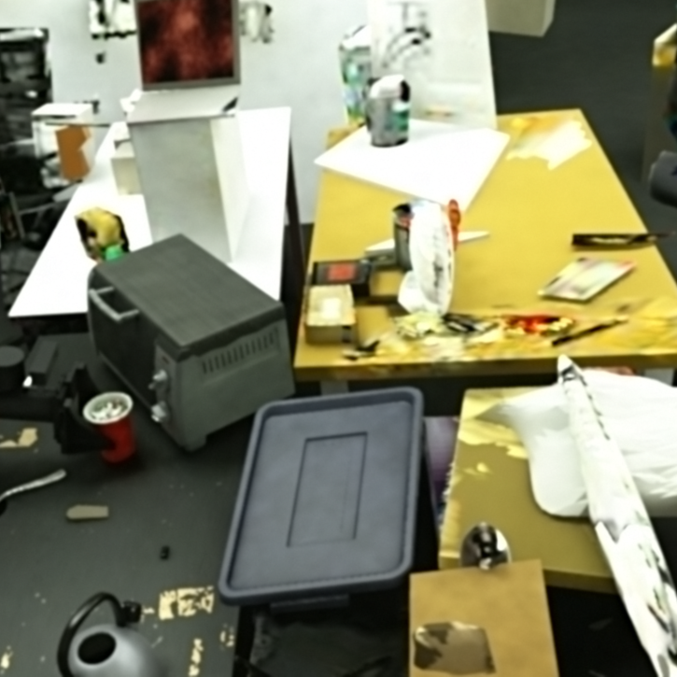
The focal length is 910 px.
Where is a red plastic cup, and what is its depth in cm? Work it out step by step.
Pixel: (116, 426)
Opposite edges: (101, 395), (129, 455)
Size in the image = √((129 − 101)² + (455 − 395)²) = 66 px
Actual size ≈ 11.2 cm
Depth = focal length × actual size ÷ size in the image = 910 × 11.2 ÷ 66 = 154.4 cm
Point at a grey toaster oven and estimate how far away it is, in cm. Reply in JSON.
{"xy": [189, 351], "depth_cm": 142.5}
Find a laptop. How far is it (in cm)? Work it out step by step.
Pixel: (176, 45)
Opposite edges: (138, 54), (240, 51)
Size in the image = √((240 − 138)² + (54 − 51)²) = 102 px
Actual size ≈ 23.3 cm
Depth = focal length × actual size ÷ size in the image = 910 × 23.3 ÷ 102 = 207.9 cm
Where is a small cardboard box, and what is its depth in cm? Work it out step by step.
Pixel: (322, 310)
Opposite edges: (303, 314), (355, 314)
Size in the image = 355 − 303 = 52 px
Actual size ≈ 9.9 cm
Depth = focal length × actual size ÷ size in the image = 910 × 9.9 ÷ 52 = 173.2 cm
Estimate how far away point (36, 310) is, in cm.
207.7
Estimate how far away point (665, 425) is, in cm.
111.5
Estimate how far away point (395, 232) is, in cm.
190.4
